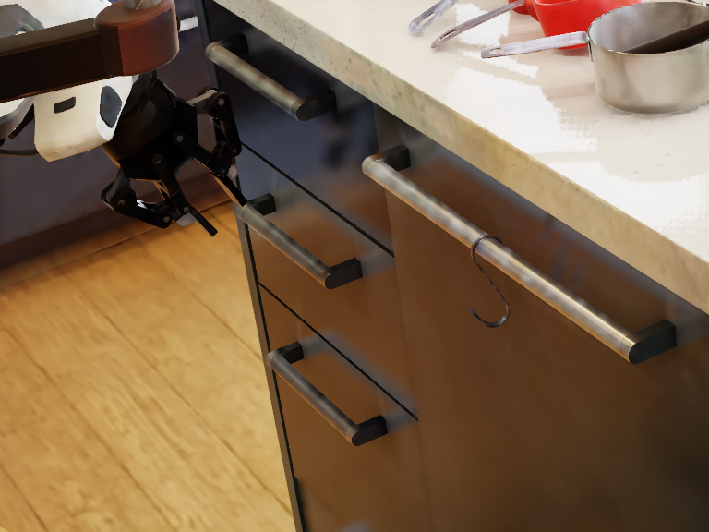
The large steel measuring cup @ (x=678, y=79) sits 119cm from the camera.
The camera is separated from the red measuring cup @ (x=440, y=6) by 138cm.
The depth of point (x=543, y=528) is 140cm.
The depth of point (x=636, y=191) is 112cm.
Ranking point (x=617, y=67) and point (x=66, y=240) by depth, the farther comes out as point (x=66, y=240).
Measured point to point, point (x=408, y=24) and point (x=66, y=240) are 178cm apart.
Measured in 3D, the distance from the red measuring cup @ (x=440, y=6) to the large steel measuring cup @ (x=678, y=79) is 25cm.
